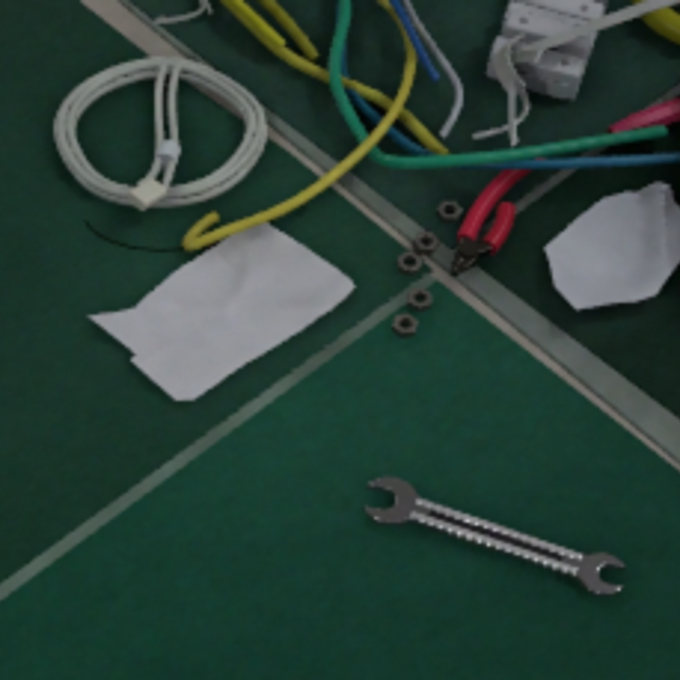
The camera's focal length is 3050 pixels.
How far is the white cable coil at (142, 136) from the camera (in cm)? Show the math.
Actual size ≈ 11.2 cm
Endpoints: (59, 153), (264, 112)
Apparent size = √((264 − 59)² + (153 − 112)²) = 209 px
Depth = focal length × actual size / apparent size = 3050 × 11.2 / 209 = 163.4 cm
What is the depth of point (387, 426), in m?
1.51
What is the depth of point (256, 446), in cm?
149.7
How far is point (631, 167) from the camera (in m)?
1.62
